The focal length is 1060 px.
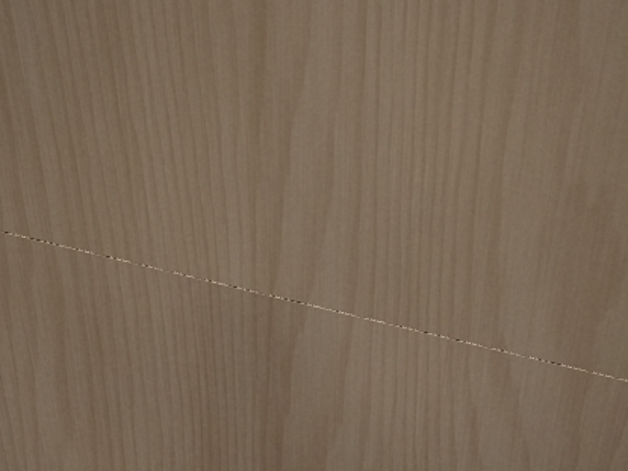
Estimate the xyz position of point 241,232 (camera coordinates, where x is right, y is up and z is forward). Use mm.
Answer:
(-31, 1, 455)

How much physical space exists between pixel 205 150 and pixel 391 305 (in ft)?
0.331

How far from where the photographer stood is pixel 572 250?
15.75 inches

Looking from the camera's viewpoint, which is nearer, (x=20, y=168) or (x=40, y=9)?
(x=40, y=9)

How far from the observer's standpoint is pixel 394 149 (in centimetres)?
40.6

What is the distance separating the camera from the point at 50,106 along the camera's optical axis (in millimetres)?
458

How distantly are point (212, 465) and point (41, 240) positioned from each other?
0.144 meters

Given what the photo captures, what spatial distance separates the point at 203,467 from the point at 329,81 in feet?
0.780

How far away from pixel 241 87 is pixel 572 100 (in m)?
0.128

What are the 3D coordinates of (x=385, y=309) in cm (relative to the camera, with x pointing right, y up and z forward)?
(3.0, -3.1, 44.8)

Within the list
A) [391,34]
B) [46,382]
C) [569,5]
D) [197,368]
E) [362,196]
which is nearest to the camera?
[569,5]

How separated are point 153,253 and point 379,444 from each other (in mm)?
136

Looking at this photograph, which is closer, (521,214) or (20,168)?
(521,214)

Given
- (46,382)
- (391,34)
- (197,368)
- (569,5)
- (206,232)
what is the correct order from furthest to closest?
1. (46,382)
2. (197,368)
3. (206,232)
4. (391,34)
5. (569,5)

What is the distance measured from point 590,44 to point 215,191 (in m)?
0.169

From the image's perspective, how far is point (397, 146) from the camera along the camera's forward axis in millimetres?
405

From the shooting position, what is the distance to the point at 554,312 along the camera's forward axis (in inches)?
16.44

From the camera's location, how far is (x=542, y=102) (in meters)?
0.374

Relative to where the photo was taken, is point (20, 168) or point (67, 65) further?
point (20, 168)

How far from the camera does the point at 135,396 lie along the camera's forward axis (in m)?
0.537

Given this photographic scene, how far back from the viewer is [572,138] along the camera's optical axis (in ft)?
1.236

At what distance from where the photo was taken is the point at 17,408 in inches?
22.77

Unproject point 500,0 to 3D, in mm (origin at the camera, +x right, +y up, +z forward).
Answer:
(63, 79, 361)
